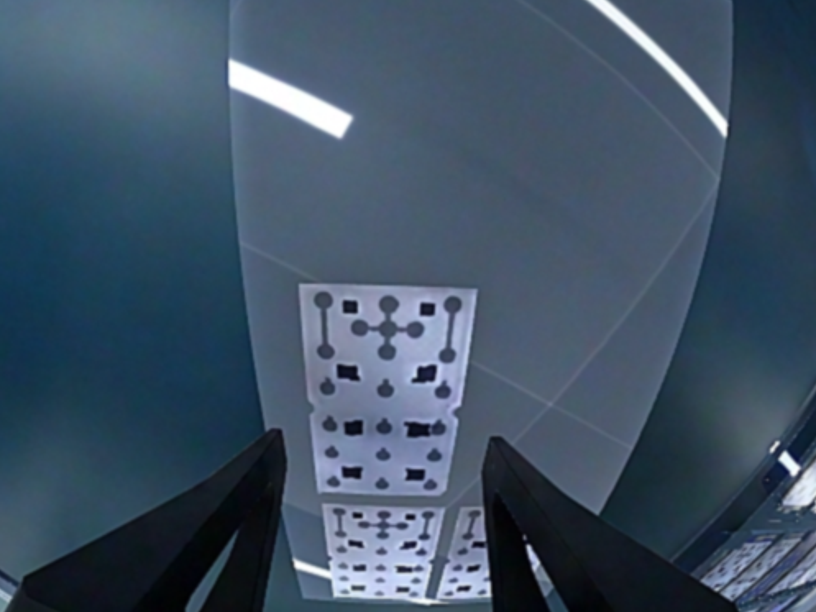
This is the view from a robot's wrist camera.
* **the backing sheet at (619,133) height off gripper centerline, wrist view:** 8.2 cm up
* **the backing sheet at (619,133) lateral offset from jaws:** 5.4 cm to the right
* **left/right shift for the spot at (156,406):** 7.8 cm to the left
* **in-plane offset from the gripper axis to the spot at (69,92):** 8.7 cm to the left, then 9.8 cm up
